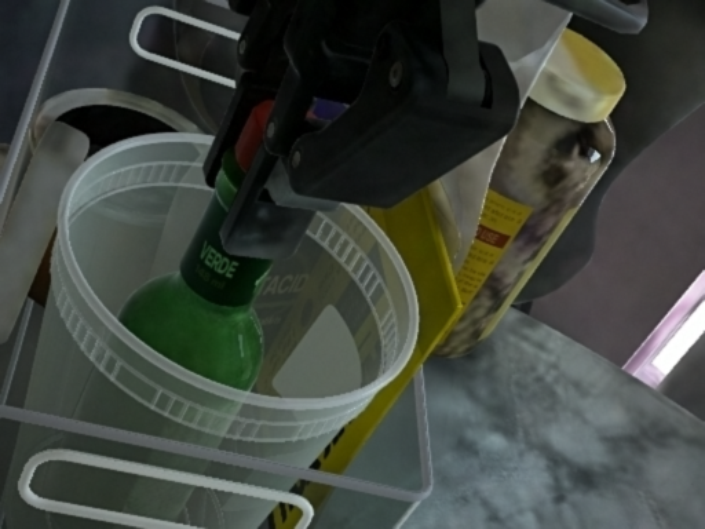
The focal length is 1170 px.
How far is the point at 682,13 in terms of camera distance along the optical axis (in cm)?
136.7

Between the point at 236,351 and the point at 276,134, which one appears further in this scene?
the point at 236,351

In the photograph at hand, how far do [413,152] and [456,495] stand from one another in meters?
0.29

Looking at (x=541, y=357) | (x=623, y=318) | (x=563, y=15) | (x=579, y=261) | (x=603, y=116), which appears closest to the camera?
(x=563, y=15)

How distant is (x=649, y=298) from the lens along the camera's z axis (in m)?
1.65

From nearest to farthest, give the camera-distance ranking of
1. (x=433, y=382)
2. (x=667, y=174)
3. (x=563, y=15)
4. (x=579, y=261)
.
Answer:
(x=563, y=15)
(x=433, y=382)
(x=579, y=261)
(x=667, y=174)

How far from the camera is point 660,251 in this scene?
1.62m

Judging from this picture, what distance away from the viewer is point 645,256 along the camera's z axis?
5.368 feet

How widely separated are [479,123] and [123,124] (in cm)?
31.1

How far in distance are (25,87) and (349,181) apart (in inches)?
30.45

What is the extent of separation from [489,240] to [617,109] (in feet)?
3.12

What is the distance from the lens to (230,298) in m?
0.34

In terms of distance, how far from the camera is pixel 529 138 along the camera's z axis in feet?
1.62

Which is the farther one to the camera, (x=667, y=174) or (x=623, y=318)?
(x=623, y=318)

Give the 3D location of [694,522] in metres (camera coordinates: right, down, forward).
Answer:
(0.167, 0.126, 0.571)

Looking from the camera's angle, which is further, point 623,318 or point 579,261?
point 623,318

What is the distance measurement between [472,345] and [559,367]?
65 millimetres

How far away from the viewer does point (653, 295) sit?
1.65 meters

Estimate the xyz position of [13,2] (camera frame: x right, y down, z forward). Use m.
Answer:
(-0.270, -0.209, 0.932)

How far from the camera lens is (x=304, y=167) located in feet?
0.90

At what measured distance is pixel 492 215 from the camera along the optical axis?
515mm

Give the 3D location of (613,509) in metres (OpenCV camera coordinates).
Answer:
(0.124, 0.116, 0.554)

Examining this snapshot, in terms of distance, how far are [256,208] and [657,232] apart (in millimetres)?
1375
